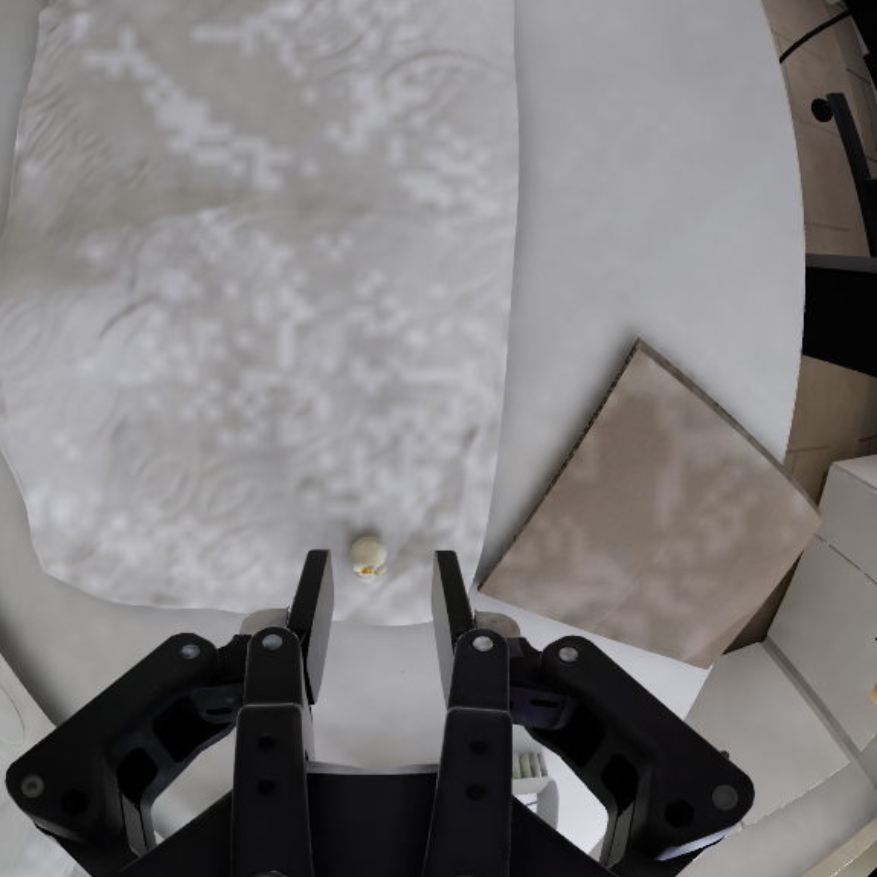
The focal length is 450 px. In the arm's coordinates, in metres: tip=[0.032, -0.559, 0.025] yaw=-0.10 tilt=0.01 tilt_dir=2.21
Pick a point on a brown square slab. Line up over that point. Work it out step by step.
Brown square slab: at (624, 511)
Spot straight below the gripper: (381, 554)
Offset right in the picture ≈ 0.089 m
Offset up in the picture ≈ 0.010 m
Picture right, in the arm's axes = (cos(yaw), sin(yaw)) = (cos(-0.10), sin(-0.10)) = (0.995, -0.100)
Picture up, in the arm's axes = (-sin(yaw), cos(yaw)) = (0.100, 0.995)
Move = offset right × picture right + offset up × picture up = 0.089 × (0.995, -0.100) + 0.010 × (0.100, 0.995) = (0.090, 0.001) m
Target = tip + move = (0.032, -0.559) + (0.090, 0.001) = (0.122, -0.558) m
Distance to move = √(0.090² + 0.001²) = 0.090 m
Lined up to begin with (within 0.02 m)? 0.090 ≥ 0.02, so no
